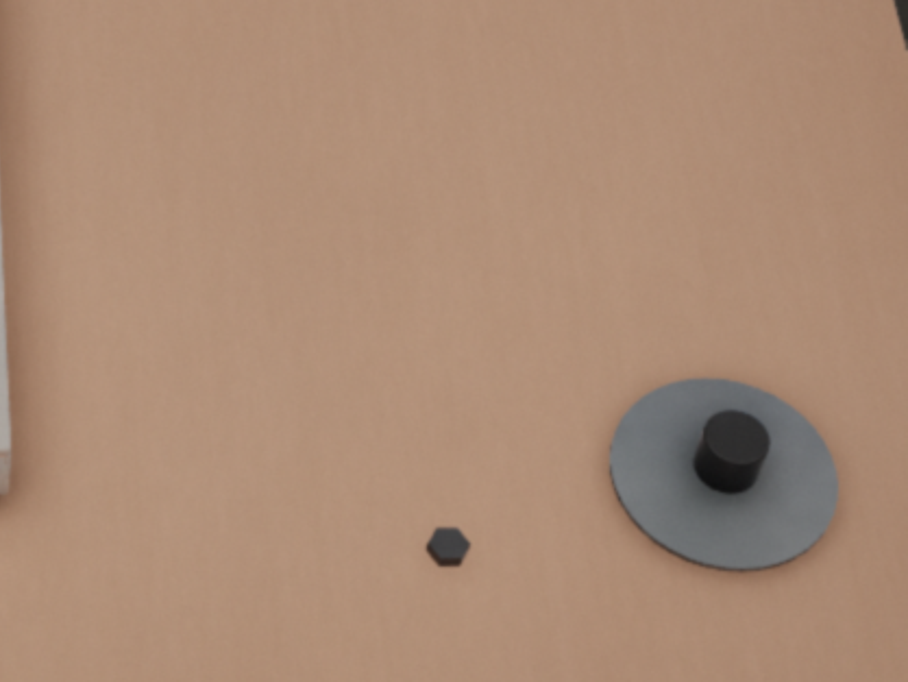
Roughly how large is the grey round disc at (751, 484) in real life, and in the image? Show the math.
True size ≈ 7.6 cm
Opposite edges: (612, 438), (833, 511)
Apparent size = √((833 − 612)² + (511 − 438)²) = 233 px
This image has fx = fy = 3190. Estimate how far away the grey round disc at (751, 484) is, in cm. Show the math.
Depth = focal length × true size / apparent size = 3190 × 7.6 / 233 = 104.1 cm
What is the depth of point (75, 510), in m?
1.022
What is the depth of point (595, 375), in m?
1.074
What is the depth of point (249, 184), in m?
1.114
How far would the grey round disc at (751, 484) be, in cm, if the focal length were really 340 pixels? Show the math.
Depth = focal length × true size / apparent size = 340 × 7.6 / 233 = 11.1 cm
